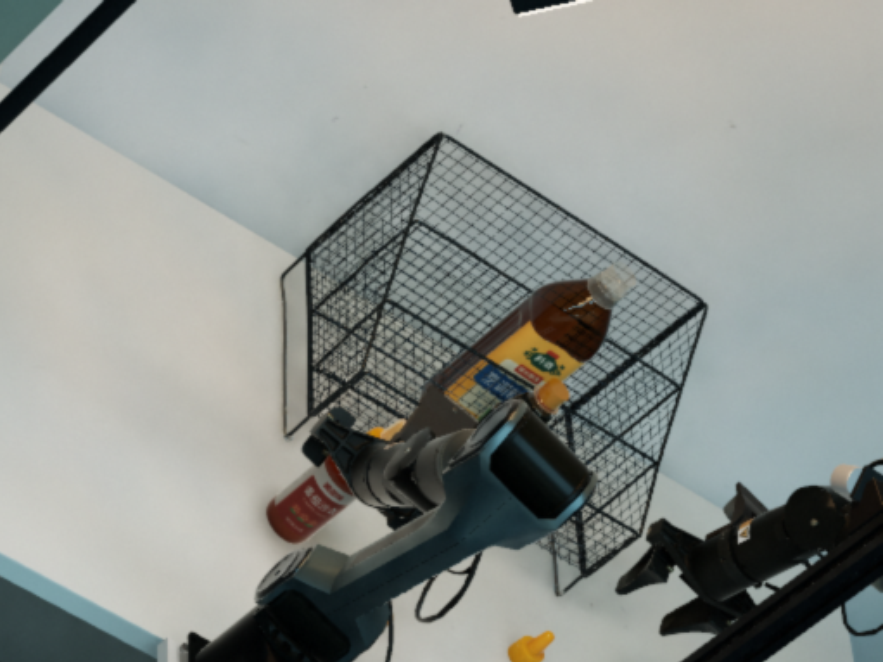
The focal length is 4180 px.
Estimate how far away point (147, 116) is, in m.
3.988
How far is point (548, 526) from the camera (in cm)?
333.1
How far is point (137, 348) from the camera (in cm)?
386.7
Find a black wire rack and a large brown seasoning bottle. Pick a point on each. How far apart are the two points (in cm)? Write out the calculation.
Black wire rack: at (438, 139), depth: about 395.7 cm
Large brown seasoning bottle: at (560, 324), depth: about 393.5 cm
Difference across the image: about 21.0 cm
Depth difference = 395.7 - 393.5 = 2.2 cm
Distance = sqrt(difference across the image^2 + depth difference^2) = sqrt(21.0^2 + 2.2^2) = 21.1 cm
